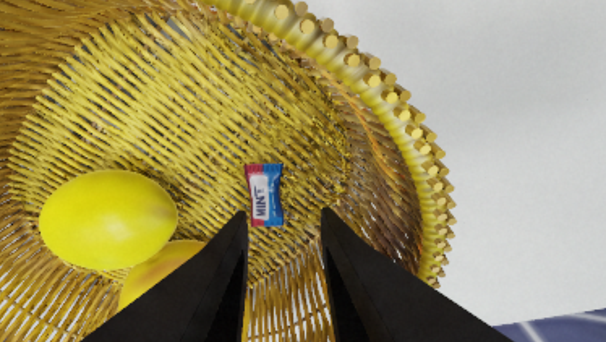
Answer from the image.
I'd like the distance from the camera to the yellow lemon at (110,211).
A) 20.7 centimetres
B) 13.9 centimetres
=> B
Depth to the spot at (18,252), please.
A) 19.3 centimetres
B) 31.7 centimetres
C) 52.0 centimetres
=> A
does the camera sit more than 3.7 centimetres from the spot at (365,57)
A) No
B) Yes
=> B
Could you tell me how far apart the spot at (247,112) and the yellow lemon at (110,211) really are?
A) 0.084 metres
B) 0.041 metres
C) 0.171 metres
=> A
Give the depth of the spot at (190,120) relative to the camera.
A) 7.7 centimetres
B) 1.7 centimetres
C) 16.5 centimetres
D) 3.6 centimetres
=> C
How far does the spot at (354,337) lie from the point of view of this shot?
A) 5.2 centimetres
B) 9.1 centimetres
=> B
